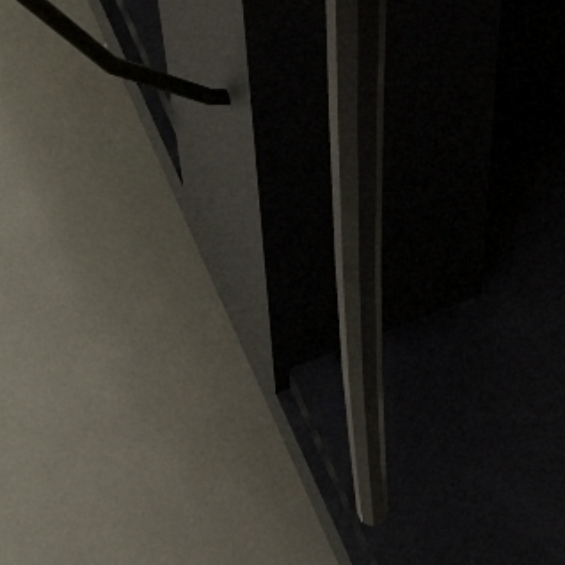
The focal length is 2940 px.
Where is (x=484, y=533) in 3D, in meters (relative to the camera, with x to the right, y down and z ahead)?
(0.061, 0.076, 0.887)

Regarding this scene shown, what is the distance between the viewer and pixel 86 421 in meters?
1.047

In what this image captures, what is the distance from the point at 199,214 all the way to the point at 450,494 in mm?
126

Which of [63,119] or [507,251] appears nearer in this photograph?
[507,251]

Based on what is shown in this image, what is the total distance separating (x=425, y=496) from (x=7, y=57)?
30.9cm

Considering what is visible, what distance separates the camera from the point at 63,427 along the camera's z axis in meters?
1.047

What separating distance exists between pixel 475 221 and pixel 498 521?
9.2 centimetres

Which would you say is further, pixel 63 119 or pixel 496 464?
pixel 63 119

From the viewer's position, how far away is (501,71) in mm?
927

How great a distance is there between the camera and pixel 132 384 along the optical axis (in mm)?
1053

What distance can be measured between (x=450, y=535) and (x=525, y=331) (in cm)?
7.2

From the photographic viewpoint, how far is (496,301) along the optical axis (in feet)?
3.022

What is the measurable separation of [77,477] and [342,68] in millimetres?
803

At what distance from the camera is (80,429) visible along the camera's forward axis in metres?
1.046

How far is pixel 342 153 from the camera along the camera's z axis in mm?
266

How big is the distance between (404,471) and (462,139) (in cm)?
12.3

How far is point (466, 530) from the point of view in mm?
888

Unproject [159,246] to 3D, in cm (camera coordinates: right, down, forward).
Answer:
(-4.5, -1.3, 107.8)

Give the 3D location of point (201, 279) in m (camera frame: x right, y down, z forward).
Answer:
(-0.029, -0.001, 1.071)

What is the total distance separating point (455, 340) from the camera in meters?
0.916
